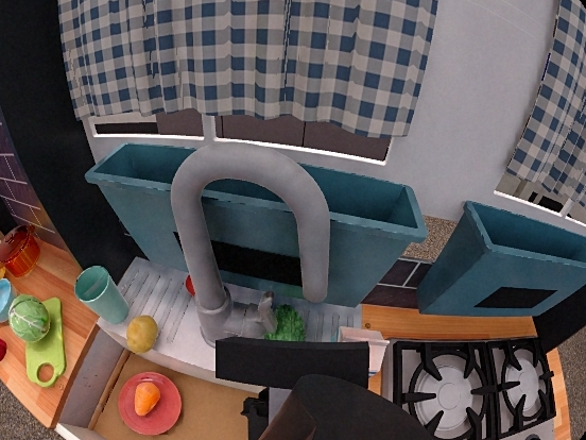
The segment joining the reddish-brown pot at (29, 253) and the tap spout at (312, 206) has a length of 18.1 inches.
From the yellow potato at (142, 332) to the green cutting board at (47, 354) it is 6.3 inches.
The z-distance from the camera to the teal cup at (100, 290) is 9.4 inches.
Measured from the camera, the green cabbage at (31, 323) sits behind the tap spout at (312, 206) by 1.8 inches.
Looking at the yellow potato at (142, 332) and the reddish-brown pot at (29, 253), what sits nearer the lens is the yellow potato.
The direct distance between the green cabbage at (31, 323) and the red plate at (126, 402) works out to 6.5 inches.
